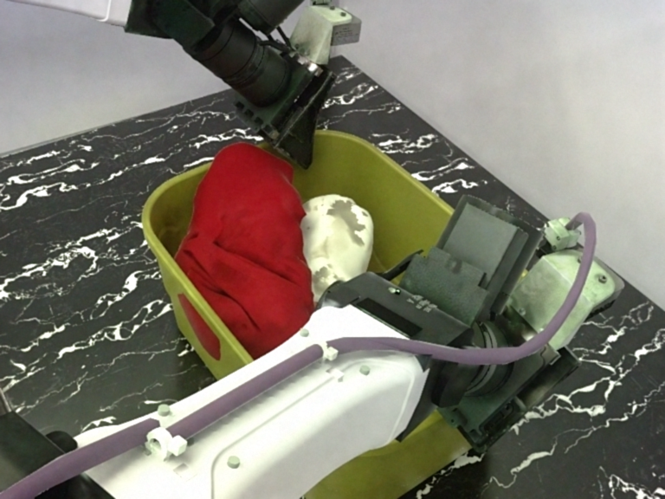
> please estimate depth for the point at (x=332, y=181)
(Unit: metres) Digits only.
0.925
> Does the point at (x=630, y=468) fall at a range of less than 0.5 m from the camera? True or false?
false
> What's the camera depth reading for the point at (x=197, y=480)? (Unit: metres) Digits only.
0.264
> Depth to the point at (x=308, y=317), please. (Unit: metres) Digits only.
0.707
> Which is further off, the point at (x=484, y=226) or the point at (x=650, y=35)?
point at (x=650, y=35)
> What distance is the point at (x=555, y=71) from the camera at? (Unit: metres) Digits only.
0.983
